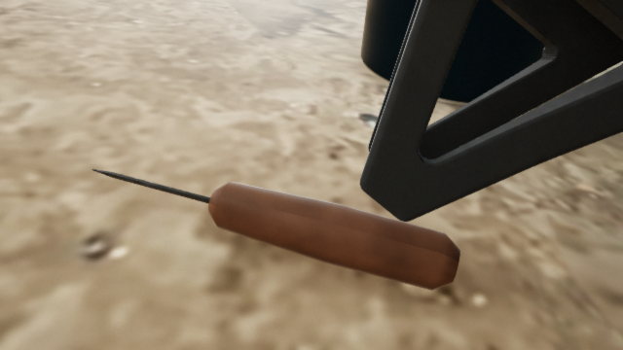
> Give me the range from the camera to pixel <499, 151>. In millimeters, please. Answer in JSON.
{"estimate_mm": 116}
> Give me the range from the camera to pixel <552, 39>. In millimeters, please. Answer in JSON.
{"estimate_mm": 162}
> Give me the range from the camera to pixel <436, 233>. In millimeters, please. Answer in JSON.
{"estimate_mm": 156}
> Give me the range from the camera to pixel <573, 125>. In millimeters, please. Answer in JSON.
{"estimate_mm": 109}
